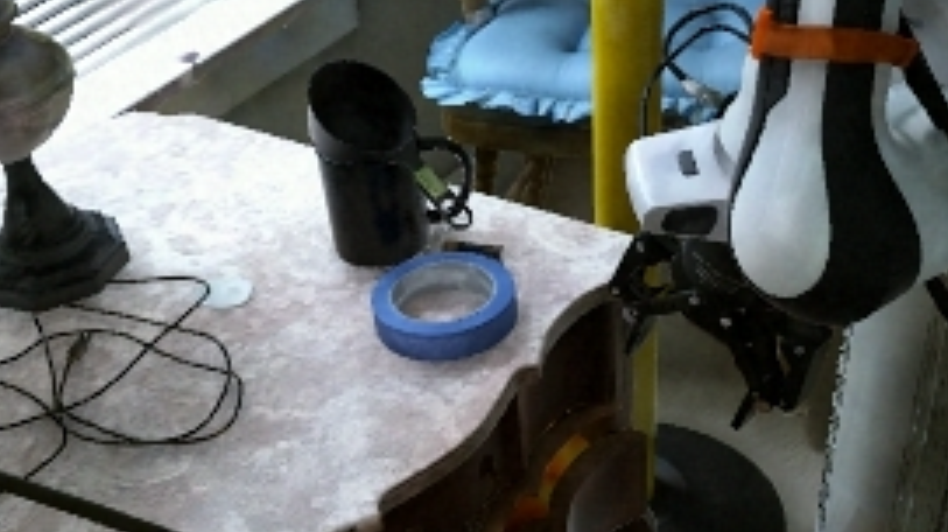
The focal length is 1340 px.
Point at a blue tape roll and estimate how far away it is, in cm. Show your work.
Location: (418, 341)
Edge pixels: (370, 306), (516, 306)
Span in pixels = 516 − 370 = 146 px
True span ≈ 10.9 cm
Depth = focal length × true span / span in pixels = 1340 × 10.9 / 146 = 100.0 cm
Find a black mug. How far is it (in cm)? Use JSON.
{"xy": [386, 197], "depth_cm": 104.7}
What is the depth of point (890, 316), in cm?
106.0
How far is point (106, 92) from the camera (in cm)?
153.4
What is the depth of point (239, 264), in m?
1.129
